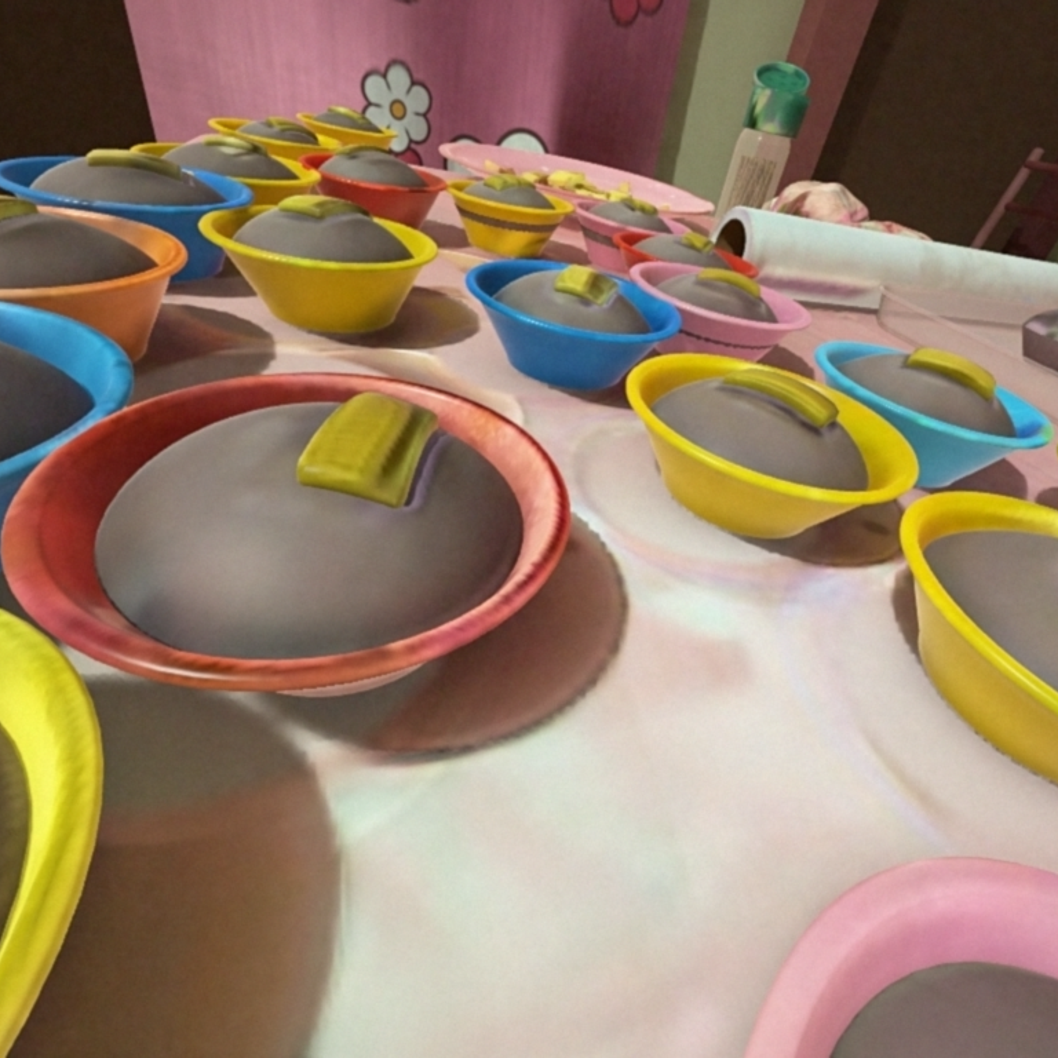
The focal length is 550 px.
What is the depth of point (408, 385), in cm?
11.6
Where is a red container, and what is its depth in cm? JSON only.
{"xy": [127, 528], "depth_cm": 7.3}
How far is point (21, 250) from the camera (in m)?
0.126
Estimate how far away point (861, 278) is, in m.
0.354
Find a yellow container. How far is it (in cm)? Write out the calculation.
Position in the image: (710, 484)
Endpoints: (639, 417), (904, 493)
Apparent size = √((904 − 639)² + (493 − 417)²) = 276 px
Real size ≈ 6.2 cm
Depth = focal length × real size ÷ apparent size = 550 × 6.2 ÷ 276 = 12.4 cm
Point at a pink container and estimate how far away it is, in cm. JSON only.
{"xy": [969, 926], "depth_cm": 5.8}
